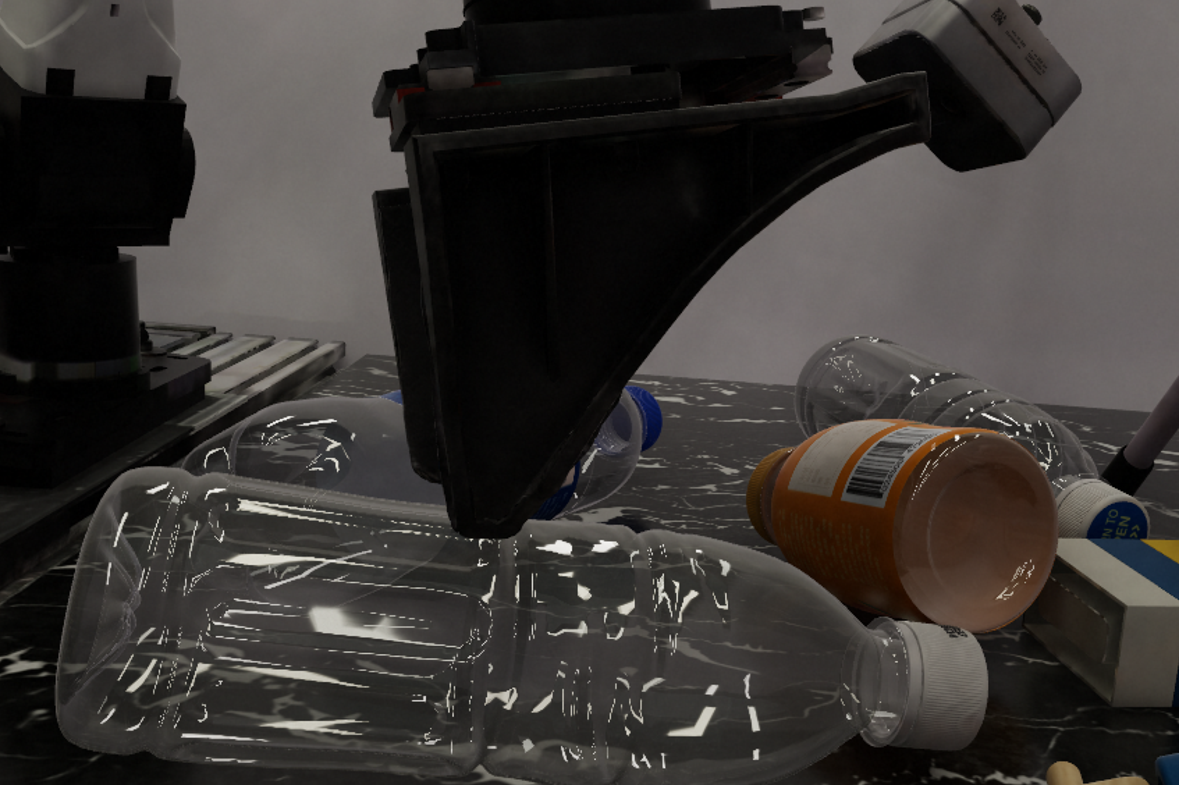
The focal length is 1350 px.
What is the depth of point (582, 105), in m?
0.242
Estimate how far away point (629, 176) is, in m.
0.265
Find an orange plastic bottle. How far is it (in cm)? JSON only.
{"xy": [888, 493], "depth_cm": 40.7}
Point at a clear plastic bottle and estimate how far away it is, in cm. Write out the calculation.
Pixel: (394, 599)
Opposite edges: (68, 601), (920, 701)
Apparent size = √((920 - 68)² + (701 - 601)²) = 858 px
Physical size ≈ 19.4 cm
Distance from the camera = focal length × physical size / apparent size = 1350 × 19.4 / 858 = 30.5 cm
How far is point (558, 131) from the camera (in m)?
0.241
